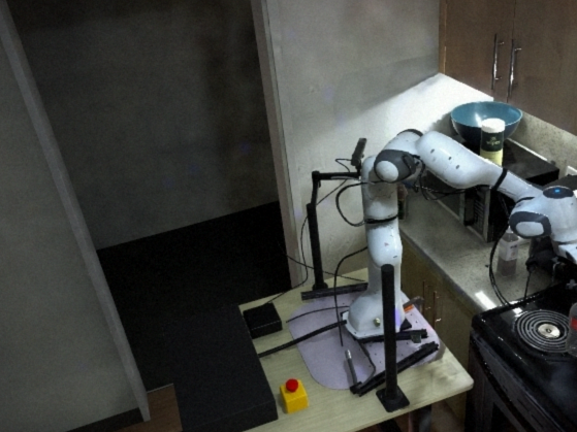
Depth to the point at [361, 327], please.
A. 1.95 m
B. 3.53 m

A

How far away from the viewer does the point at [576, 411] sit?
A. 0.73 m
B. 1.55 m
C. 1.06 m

B

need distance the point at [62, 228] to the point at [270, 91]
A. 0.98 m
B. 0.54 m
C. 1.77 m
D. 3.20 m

A

